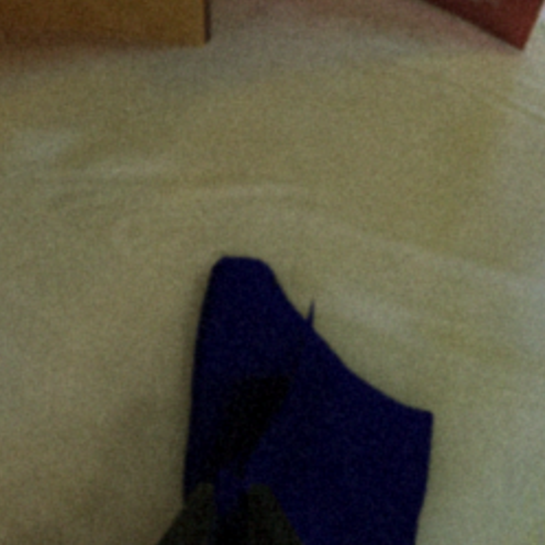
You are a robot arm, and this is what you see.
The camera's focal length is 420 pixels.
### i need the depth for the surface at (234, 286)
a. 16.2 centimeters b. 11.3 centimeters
a

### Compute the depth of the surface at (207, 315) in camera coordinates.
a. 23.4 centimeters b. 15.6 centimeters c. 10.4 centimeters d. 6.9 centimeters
b

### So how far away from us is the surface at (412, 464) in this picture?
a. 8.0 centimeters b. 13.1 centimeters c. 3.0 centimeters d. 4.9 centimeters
b

